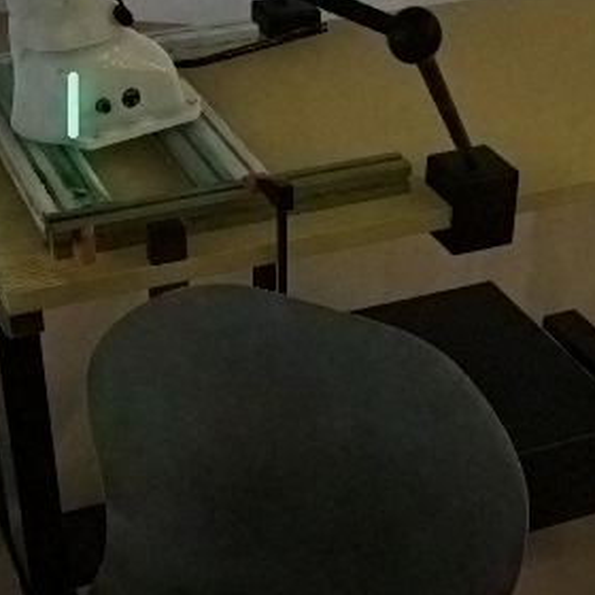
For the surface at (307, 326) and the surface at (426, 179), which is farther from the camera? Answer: the surface at (426, 179)
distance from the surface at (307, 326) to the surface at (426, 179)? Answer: 0.46 m
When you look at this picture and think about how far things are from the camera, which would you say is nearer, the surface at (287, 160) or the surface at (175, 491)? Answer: the surface at (175, 491)
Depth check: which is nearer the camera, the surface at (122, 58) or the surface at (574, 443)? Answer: the surface at (122, 58)
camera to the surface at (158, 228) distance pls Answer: 1.41 m
